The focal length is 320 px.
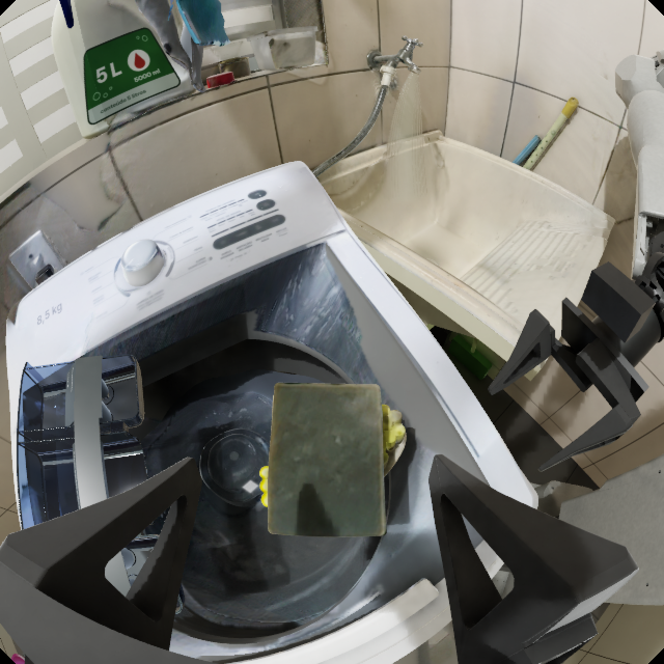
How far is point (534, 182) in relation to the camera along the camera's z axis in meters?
0.648

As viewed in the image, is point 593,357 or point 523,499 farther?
point 523,499

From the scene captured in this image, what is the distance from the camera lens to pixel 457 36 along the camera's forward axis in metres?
0.577

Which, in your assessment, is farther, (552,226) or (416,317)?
(552,226)

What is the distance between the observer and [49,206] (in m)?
0.332

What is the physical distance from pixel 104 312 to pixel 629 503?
725 millimetres

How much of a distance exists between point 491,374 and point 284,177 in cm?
127.8

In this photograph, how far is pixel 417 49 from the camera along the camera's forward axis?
0.574 m

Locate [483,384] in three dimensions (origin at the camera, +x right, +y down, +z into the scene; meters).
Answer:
(0.698, 0.240, 1.323)

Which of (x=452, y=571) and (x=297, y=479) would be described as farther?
(x=297, y=479)

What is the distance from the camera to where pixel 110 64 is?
264 millimetres

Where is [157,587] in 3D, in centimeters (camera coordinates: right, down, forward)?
(-5.7, 8.3, 6.7)

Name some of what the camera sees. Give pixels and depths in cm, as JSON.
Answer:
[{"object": "clear plastic tub", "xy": [273, 45], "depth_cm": 40.2}, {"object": "scrub sponge", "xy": [335, 445], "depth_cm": 20.5}, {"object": "white washing machine", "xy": [200, 246], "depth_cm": 37.2}, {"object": "washing machine knob", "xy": [148, 257], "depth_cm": 33.3}, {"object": "grey hose", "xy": [358, 139], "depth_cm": 58.7}, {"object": "grey bar", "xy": [88, 411], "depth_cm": 22.2}]

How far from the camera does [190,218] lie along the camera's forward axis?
38.8 centimetres

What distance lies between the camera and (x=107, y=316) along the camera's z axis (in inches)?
13.06

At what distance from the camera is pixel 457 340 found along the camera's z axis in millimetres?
1354

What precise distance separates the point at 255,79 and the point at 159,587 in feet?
2.171

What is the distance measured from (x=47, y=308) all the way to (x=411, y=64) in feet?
2.649
